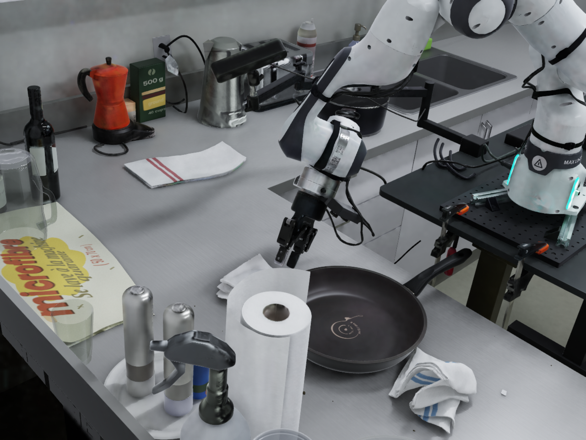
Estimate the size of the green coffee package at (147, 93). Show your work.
Actual size ≈ 19.6 cm
Edges: (147, 59), (148, 120)
Apparent size = sqrt((148 - 147)^2 + (120 - 59)^2) = 61 px
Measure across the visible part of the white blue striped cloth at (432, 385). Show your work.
Actual size ≈ 12.3 cm
Edges: (403, 368), (460, 401)
Apparent size = sqrt((460 - 403)^2 + (401 - 368)^2) = 66 px
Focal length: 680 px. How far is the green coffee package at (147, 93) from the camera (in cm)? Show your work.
Depth = focal length * actual size / apparent size = 680 * 19.6 / 61 = 218.5 cm
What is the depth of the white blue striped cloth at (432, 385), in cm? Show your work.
Depth = focal length * actual size / apparent size = 680 * 12.3 / 66 = 126.7 cm
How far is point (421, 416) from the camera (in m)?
1.225
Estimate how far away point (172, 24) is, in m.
2.250
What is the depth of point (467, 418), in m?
1.249
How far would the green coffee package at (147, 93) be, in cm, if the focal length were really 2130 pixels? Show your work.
Depth = focal length * actual size / apparent size = 2130 * 19.6 / 61 = 684.4 cm
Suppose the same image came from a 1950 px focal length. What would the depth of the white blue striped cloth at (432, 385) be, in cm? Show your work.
Depth = focal length * actual size / apparent size = 1950 * 12.3 / 66 = 363.4 cm
